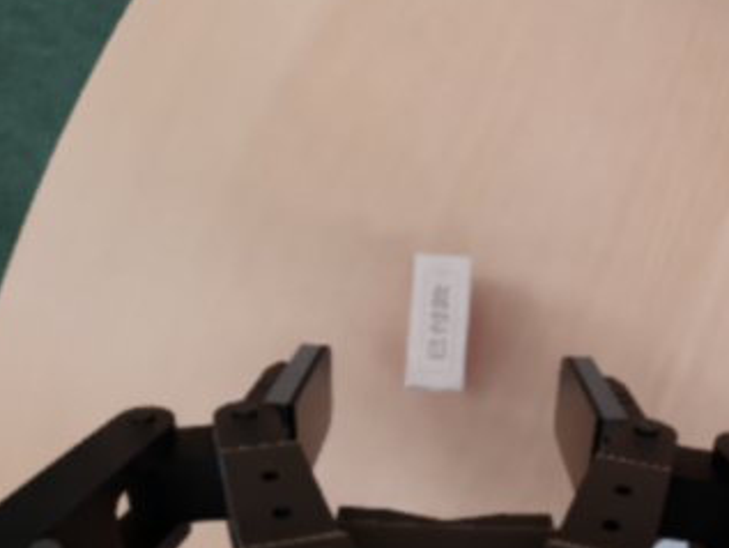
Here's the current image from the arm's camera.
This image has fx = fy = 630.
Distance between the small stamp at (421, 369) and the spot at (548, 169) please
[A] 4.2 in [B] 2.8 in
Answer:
A
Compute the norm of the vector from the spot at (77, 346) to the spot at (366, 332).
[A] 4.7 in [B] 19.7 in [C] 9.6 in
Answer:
A
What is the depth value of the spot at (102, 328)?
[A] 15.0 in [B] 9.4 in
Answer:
B
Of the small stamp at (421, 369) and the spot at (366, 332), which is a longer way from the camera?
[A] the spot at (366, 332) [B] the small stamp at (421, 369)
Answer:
A
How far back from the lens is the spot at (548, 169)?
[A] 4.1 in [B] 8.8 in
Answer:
B
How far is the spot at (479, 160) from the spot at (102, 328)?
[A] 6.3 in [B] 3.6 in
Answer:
A
